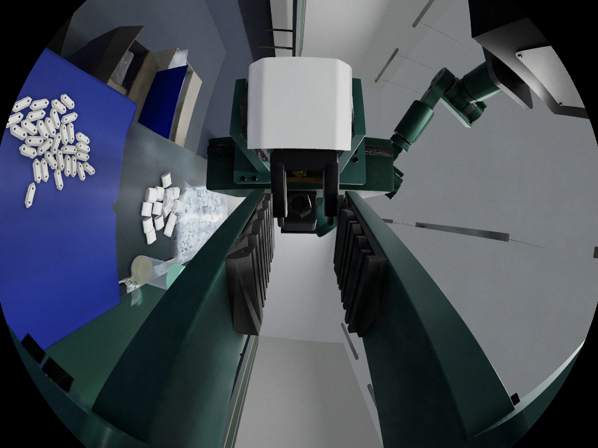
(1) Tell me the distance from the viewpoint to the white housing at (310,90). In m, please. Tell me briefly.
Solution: Somewhere near 0.056 metres.
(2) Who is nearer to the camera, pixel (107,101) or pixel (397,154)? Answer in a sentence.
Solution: Pixel (107,101) sits closer.
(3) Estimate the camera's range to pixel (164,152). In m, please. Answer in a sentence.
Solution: The depth is 0.450 metres.
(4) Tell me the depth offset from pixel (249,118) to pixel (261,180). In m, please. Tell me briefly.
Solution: by 0.080 metres
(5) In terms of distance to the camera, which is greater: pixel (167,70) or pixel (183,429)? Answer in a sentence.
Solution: Pixel (167,70) is farther.
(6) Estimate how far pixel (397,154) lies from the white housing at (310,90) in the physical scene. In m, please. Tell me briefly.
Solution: Roughly 0.526 metres in a straight line.
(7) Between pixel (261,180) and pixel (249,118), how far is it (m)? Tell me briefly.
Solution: Looks like 0.080 metres.
